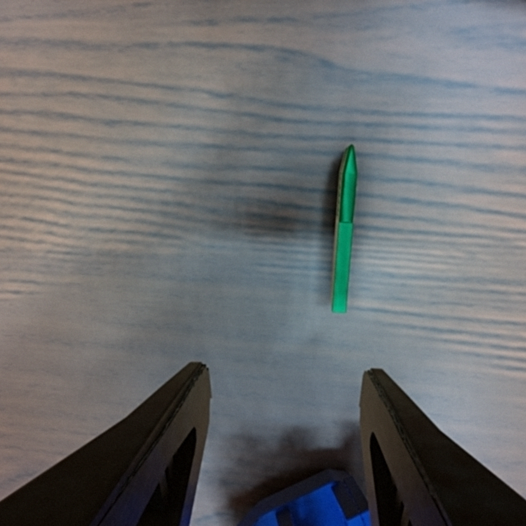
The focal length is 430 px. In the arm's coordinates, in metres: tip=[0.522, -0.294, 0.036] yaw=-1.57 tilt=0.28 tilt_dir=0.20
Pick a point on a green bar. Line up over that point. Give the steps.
Green bar: pixel (341, 272)
Going straight down, the gripper lands at: (298, 311)
Error right in the image: about 0.013 m
Error up in the image: about 0.020 m
Image right, in the arm's axes = (cos(yaw), sin(yaw)) = (cos(-1.57), sin(-1.57)) = (0.001, -1.000)
Image up, in the arm's axes = (-sin(yaw), cos(yaw)) = (1.000, 0.001)
Move = error right * image right + error up * image up = 0.013 * (0.001, -1.000) + 0.020 * (1.000, 0.001) = (0.020, -0.013) m
Target = tip + move = (0.522, -0.294) + (0.020, -0.013) = (0.542, -0.307) m
Length of the move = sqrt(0.020^2 + (-0.013)^2) = 0.024 m
Already lined up (within 0.02 m)? 0.024 >= 0.02, so no
